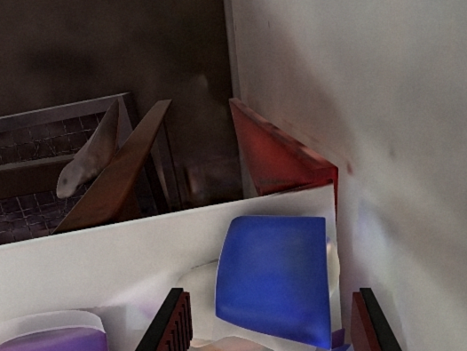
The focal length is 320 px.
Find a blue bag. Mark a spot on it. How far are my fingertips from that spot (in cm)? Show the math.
Where the fingertips would meet: pixel (271, 304), depth ~ 13.5 cm
Blue bag: pixel (293, 301), depth ~ 14.2 cm
Ahead = object depth - fingertip depth = 14.2 - 13.5 = 0.7 cm
Right of the fingertips ~ 0.9 cm
Down from the fingertips ~ 0.2 cm
Total distance = sqrt(ahead**2 + right**2 + down**2) = sqrt(0.7**2 + 0.9**2 + 0.2**2) = 1.2 cm
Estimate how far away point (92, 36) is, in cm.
79.3
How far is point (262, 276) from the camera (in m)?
0.146
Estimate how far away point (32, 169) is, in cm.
32.6
